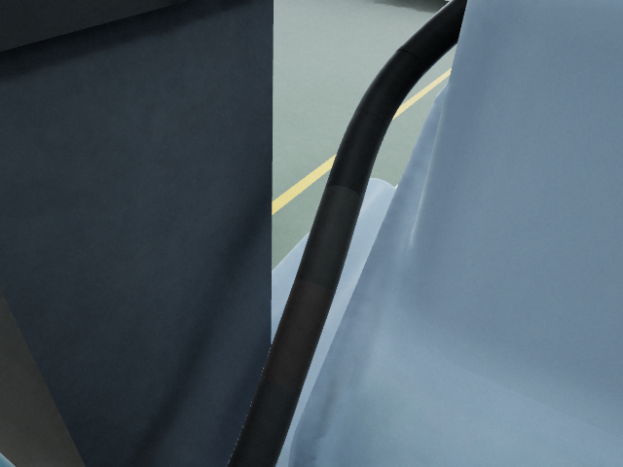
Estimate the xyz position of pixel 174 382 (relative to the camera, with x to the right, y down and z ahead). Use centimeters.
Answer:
(-6.8, 7.5, 24.1)

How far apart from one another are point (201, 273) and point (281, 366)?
0.249 feet

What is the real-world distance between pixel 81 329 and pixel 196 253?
0.200ft

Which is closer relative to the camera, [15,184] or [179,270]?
[15,184]

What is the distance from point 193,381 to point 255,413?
100mm

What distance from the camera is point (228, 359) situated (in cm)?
28.7

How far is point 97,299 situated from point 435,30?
0.578 feet

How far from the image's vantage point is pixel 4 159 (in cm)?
12.4

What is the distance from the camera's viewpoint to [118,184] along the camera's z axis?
162mm

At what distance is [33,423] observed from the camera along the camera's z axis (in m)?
0.209

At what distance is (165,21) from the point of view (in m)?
0.156

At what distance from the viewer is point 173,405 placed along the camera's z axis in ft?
0.815

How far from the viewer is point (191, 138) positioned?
0.187 meters

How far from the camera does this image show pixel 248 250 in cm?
26.1

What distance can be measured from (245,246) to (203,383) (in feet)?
0.269

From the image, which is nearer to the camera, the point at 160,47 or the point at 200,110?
the point at 160,47

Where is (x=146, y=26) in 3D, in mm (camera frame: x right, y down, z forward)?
(-51, -64, 149)

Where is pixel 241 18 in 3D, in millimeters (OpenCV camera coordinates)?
(-27, -84, 188)

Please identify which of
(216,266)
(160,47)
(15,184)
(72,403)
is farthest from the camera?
(216,266)

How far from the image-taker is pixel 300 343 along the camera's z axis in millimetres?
171

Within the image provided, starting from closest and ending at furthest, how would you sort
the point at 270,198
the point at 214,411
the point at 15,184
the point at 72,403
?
the point at 15,184 < the point at 72,403 < the point at 270,198 < the point at 214,411

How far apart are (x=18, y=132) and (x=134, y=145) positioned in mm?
41

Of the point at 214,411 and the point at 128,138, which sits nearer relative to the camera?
the point at 128,138
